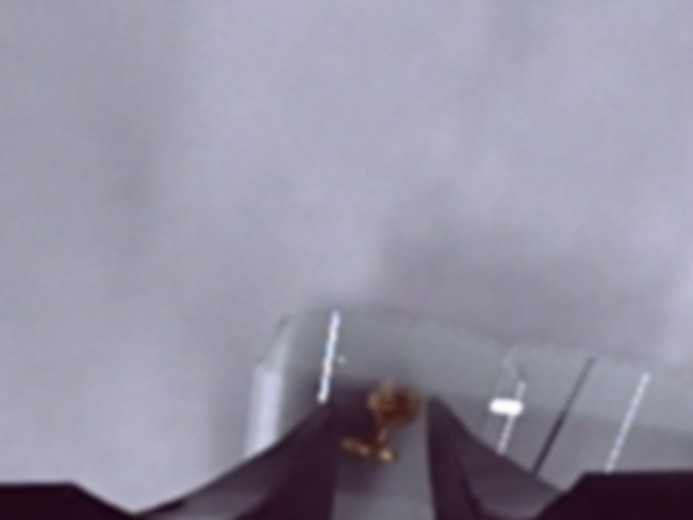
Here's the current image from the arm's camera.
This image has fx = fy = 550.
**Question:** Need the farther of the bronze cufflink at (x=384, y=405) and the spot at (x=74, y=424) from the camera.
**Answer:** The spot at (x=74, y=424) sits farther back.

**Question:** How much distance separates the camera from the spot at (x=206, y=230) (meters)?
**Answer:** Its depth is about 0.152 meters.

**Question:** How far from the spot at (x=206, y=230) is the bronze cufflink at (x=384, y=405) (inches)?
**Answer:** About 2.5 inches apart.

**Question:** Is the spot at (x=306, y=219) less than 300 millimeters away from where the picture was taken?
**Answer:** Yes

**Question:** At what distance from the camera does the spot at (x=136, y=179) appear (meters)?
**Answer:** Approximately 0.150 meters.

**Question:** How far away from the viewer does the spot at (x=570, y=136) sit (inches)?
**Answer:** I'd say 5.5 inches.

